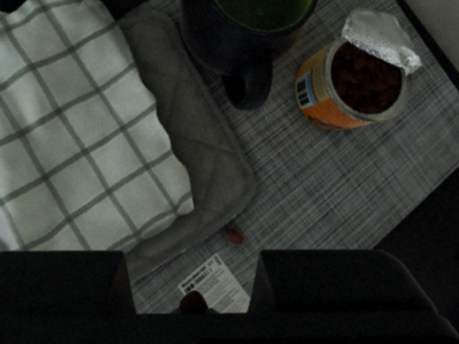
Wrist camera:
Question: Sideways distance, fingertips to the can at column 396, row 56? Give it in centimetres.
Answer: 17.7 cm to the right

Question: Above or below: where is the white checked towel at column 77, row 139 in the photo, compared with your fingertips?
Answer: above

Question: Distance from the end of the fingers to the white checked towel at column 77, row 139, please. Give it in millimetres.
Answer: ~190 mm

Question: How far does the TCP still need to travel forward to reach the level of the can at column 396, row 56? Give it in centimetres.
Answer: ~20.4 cm

